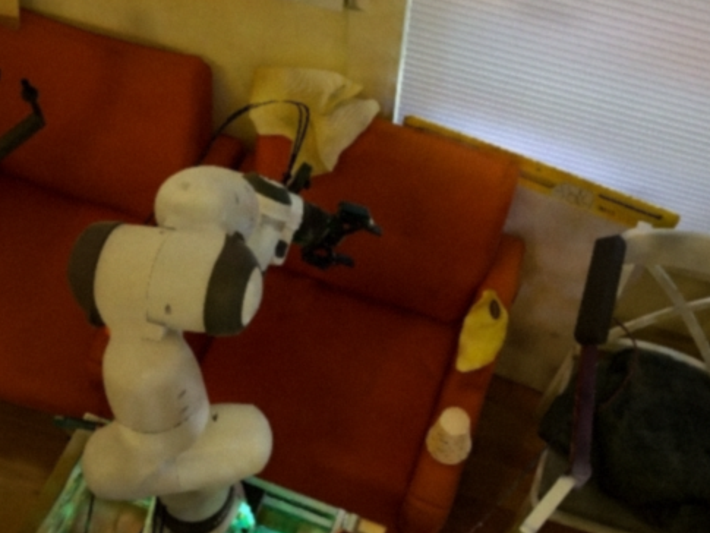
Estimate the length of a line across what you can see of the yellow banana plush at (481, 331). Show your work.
Physical size ≈ 9.3 cm
Endpoints: (462, 326), (504, 338)
Apparent size = √((504 − 462)² + (338 − 326)²) = 44 px
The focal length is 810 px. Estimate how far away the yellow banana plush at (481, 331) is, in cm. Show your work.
Distance = focal length × physical size / apparent size = 810 × 9.3 / 44 = 171.2 cm
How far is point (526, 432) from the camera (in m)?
2.341
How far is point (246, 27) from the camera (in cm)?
175.3
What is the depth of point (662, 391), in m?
1.764
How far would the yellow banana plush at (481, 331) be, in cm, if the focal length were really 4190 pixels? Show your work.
Distance = focal length × physical size / apparent size = 4190 × 9.3 / 44 = 885.6 cm
